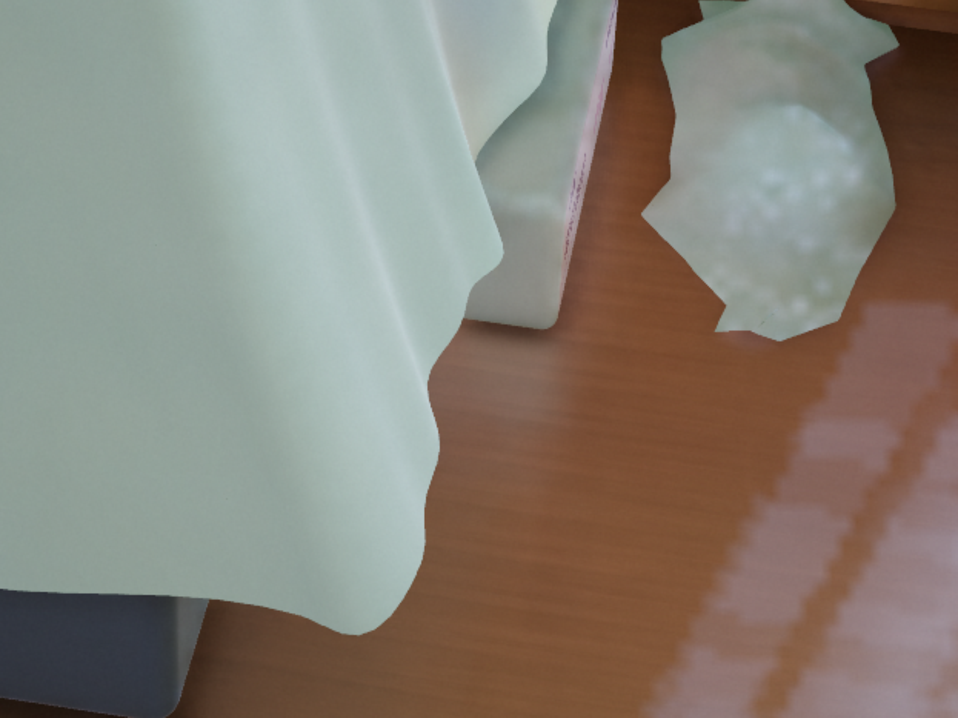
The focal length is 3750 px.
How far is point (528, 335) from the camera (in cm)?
121.6
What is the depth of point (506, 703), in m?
1.100
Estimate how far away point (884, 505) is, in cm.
116.4
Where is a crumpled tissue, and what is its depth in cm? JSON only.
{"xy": [781, 268], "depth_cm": 123.4}
